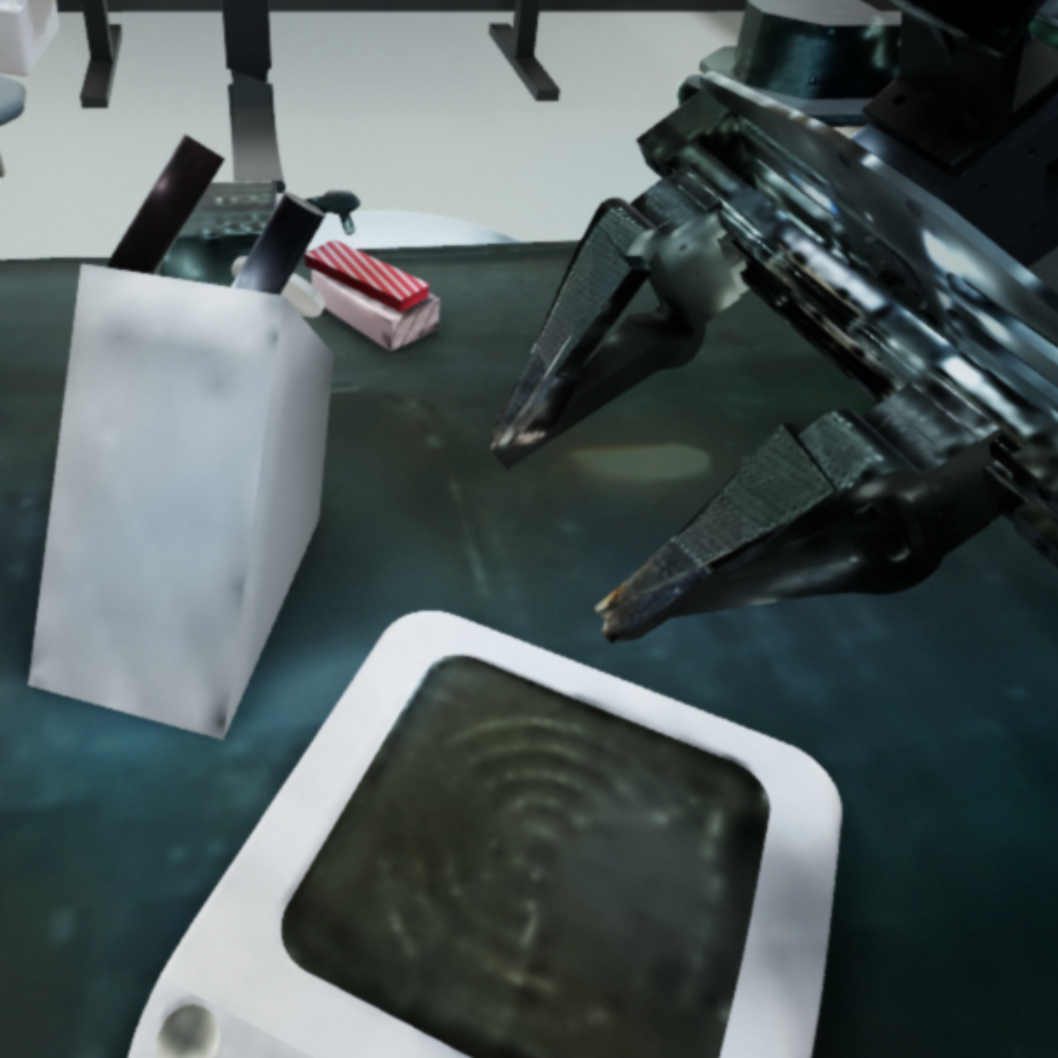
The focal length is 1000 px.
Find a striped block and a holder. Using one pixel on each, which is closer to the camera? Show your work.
Striped block: pixel (392, 293), depth ≈ 53.4 cm
Holder: pixel (190, 373), depth ≈ 33.9 cm
Depths: 33.9 < 53.4
Closer to the camera: holder
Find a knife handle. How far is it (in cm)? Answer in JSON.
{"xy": [178, 174], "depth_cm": 34.4}
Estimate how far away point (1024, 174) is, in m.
0.213
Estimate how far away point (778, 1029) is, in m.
0.253
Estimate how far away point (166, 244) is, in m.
0.352
